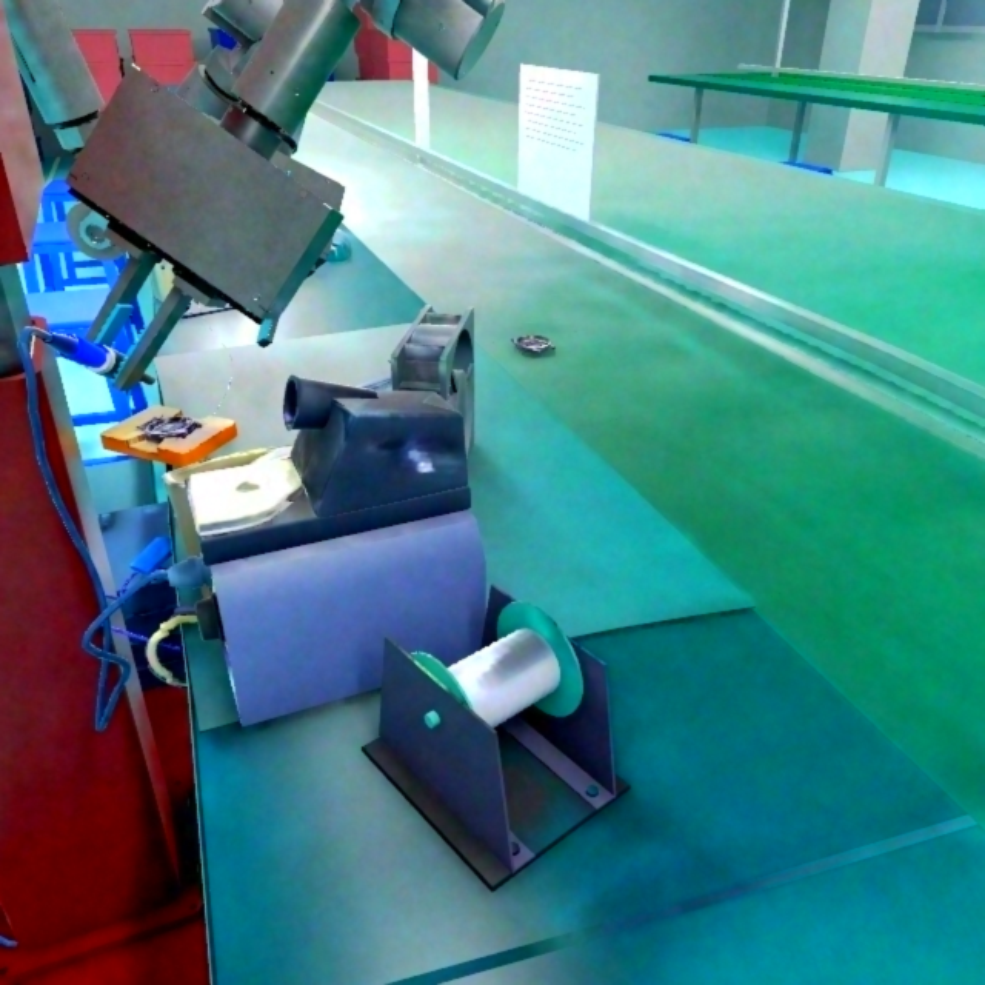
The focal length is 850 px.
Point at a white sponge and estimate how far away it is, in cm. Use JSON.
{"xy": [279, 484], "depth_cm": 47.0}
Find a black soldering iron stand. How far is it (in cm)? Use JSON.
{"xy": [417, 474], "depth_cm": 46.0}
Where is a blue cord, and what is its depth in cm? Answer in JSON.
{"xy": [50, 482], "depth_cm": 47.9}
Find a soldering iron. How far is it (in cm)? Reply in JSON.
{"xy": [66, 343], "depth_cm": 47.5}
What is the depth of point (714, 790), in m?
0.432
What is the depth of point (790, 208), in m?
1.730
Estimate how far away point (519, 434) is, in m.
0.788
